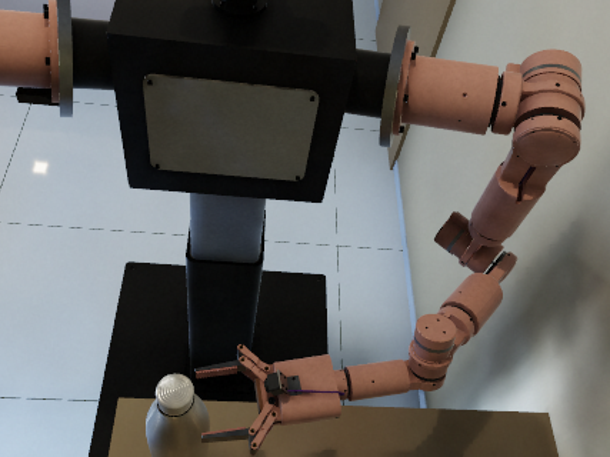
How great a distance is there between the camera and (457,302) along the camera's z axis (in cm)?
94.0

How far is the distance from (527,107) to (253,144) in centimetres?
36.5

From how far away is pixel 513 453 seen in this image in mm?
1141

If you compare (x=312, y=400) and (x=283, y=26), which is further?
(x=312, y=400)

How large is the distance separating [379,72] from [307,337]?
1019mm

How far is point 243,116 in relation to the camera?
82.5 cm

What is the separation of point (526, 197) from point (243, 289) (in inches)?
22.48

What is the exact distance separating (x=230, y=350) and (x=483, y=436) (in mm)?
583

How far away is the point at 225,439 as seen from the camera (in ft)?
2.73

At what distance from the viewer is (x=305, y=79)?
78.0 centimetres

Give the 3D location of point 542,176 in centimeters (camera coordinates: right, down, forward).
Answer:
(32.5, -7.1, 86.2)

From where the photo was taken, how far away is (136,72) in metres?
0.77

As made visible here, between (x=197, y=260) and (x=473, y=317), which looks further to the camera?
(x=197, y=260)

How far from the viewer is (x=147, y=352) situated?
64.67 inches

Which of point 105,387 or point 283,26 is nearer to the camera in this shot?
point 283,26

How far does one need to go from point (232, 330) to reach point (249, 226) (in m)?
0.37

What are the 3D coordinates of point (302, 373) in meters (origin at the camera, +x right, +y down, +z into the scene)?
(-0.004, 0.199, 0.874)

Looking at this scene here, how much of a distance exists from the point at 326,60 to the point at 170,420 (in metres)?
0.49

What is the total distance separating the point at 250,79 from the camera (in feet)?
2.56

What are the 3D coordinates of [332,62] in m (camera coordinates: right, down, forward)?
(0.032, -0.199, 0.758)

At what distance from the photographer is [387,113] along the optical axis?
0.82 meters

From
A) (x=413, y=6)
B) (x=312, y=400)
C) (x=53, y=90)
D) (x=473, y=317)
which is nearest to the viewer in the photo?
(x=53, y=90)

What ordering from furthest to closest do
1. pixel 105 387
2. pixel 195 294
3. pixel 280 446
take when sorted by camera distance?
pixel 105 387 → pixel 195 294 → pixel 280 446
